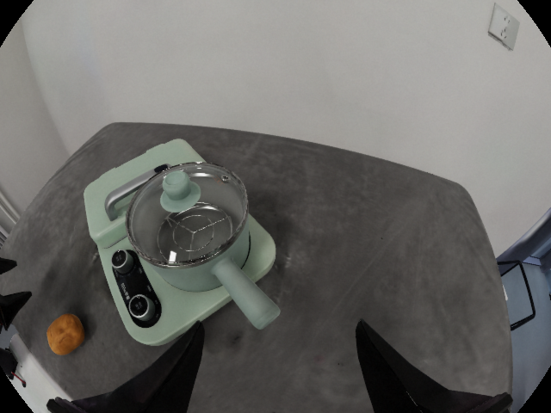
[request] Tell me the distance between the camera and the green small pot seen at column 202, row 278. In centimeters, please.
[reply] 23.4
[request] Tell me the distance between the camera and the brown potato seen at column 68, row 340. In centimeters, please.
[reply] 19.0
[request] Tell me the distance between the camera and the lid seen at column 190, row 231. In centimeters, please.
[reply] 21.0
